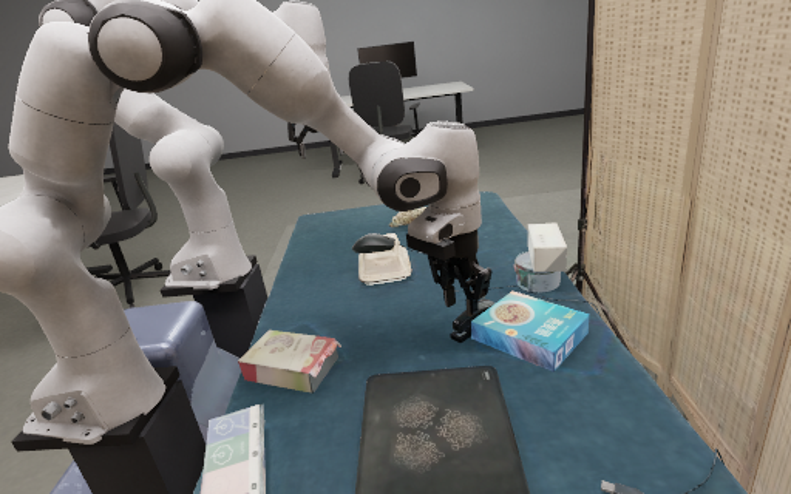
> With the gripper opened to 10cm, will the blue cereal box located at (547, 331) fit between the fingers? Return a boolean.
false
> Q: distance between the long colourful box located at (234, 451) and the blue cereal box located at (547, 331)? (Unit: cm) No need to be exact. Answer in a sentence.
It comes to 54cm.
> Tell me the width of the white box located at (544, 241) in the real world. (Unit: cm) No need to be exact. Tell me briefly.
Something like 8cm.
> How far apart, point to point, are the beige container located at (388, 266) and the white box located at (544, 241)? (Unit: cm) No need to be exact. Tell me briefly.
Best guess: 37cm.
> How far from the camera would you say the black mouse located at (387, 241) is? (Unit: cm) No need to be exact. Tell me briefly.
Depth: 117cm.
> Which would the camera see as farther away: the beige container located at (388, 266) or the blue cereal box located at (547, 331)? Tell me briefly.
The beige container.
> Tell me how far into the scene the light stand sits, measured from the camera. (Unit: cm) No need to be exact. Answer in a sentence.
The depth is 189cm.
